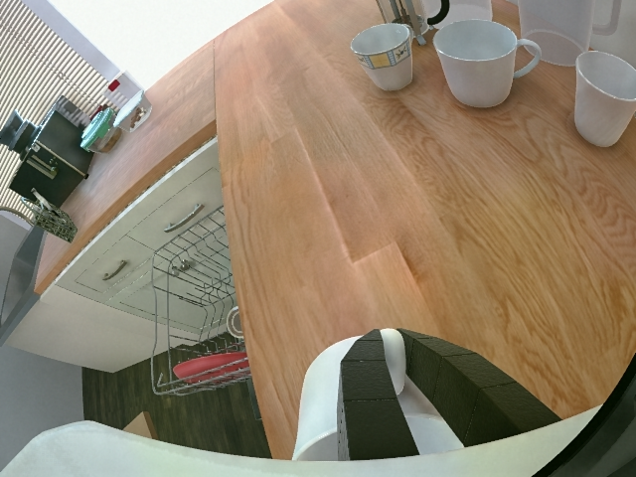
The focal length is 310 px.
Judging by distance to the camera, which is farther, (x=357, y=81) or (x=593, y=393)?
(x=357, y=81)

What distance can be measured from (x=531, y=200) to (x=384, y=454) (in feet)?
0.98

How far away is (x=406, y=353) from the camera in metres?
0.14

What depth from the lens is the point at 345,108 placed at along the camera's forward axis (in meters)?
0.43

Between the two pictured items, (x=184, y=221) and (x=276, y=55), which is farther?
(x=184, y=221)

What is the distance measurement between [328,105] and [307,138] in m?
0.07

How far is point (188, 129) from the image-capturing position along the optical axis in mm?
633

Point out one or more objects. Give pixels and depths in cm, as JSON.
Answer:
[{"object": "plain white cup", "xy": [602, 79], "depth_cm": 20.9}, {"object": "white mug", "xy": [481, 45], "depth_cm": 31.3}, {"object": "small white cup", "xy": [394, 42], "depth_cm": 38.0}, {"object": "food container", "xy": [140, 113], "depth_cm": 79.9}]

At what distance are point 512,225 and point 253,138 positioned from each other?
16.06 inches

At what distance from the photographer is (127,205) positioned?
0.69 m

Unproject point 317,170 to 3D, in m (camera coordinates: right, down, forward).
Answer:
(-0.001, -0.089, 0.397)

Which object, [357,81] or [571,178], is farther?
[357,81]

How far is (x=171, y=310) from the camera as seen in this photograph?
1.14 metres

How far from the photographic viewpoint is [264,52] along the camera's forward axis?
0.65 metres

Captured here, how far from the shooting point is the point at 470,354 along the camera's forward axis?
0.11 m

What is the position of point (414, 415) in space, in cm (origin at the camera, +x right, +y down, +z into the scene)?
(4.4, 8.0, 11.9)

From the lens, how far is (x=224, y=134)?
0.55 metres

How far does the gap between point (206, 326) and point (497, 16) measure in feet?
4.95
